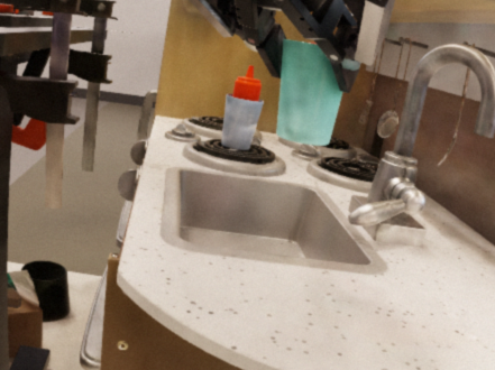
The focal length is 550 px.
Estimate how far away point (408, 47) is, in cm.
78.1
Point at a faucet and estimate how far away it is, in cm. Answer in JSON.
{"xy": [434, 57], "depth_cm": 47.0}
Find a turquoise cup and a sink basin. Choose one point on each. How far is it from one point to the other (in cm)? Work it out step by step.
Turquoise cup: pixel (300, 75), depth ≈ 34.4 cm
Sink basin: pixel (190, 222), depth ≈ 63.7 cm
Difference in the image plane ≈ 13.0 cm
Depth difference = 63.7 - 34.4 = 29.3 cm
Distance = sqrt(difference in the image plane^2 + depth difference^2) = sqrt(13.0^2 + 29.3^2) = 32.1 cm
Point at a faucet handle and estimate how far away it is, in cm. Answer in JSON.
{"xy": [400, 201], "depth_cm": 48.2}
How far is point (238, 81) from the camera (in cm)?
67.3
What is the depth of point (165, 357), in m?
0.42
